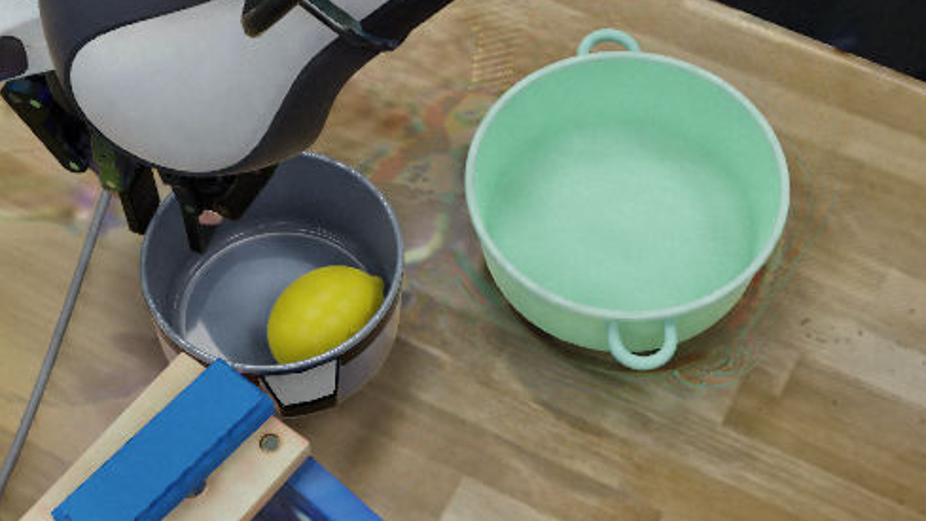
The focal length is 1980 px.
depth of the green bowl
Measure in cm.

The depth is 99.1cm.

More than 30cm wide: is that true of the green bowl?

No

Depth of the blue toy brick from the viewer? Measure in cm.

Close to 79.8cm.

